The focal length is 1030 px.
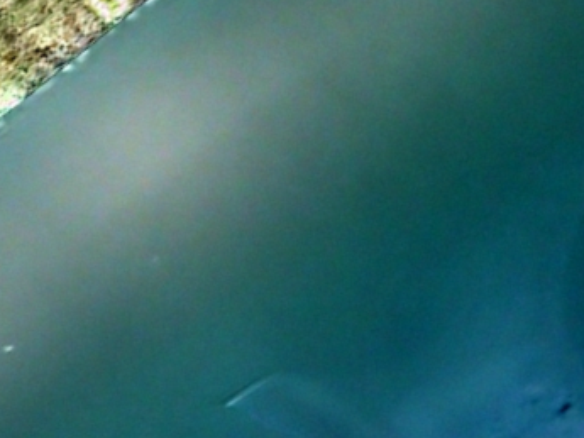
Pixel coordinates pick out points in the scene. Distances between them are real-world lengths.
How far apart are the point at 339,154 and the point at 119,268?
7.1cm

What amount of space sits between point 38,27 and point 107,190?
0.155 ft

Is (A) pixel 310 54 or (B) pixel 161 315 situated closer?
(A) pixel 310 54

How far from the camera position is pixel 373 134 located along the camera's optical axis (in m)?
0.271

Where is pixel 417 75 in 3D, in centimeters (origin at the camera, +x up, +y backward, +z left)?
(3.7, -26.4, -3.2)

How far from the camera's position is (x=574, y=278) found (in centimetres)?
28.2

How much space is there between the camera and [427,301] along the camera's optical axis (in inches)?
11.33

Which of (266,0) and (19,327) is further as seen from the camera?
(19,327)

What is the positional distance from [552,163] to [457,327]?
0.053 metres

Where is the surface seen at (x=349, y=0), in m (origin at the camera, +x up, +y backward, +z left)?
(0.054, -0.258, -0.014)

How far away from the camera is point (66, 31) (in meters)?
0.263

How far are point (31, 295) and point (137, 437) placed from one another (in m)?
0.055

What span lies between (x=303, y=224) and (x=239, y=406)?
0.062 metres

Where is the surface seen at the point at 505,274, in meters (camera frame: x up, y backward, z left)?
(-0.015, -0.283, -0.058)

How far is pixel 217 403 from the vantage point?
30.5 centimetres

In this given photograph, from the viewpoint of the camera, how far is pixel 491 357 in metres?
0.293

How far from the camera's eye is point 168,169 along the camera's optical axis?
279 millimetres

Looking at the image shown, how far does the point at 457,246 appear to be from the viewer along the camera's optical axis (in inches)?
11.06

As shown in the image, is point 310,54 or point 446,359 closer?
point 310,54

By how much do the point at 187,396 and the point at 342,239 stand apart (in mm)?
69

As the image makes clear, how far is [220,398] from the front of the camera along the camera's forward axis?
11.98 inches
